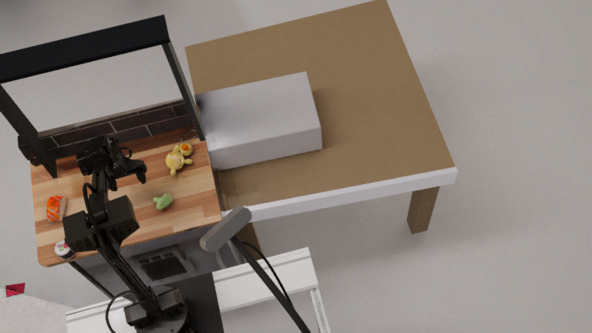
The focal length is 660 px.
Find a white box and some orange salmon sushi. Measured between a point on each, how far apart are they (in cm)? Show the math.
White box: pixel (266, 119), depth ≈ 152.6 cm
Orange salmon sushi: pixel (52, 203), depth ≈ 141.6 cm
Difference across the image ≈ 48.9 cm
Depth difference = 152.6 - 141.6 = 11.0 cm
Distance = √(difference across the image² + depth difference²) = √(48.9² + 11.0²) = 50.1 cm
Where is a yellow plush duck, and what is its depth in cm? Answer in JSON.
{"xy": [177, 163], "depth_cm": 143.5}
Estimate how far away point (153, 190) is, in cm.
144.4
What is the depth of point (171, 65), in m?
1.250
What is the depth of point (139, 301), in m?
1.135
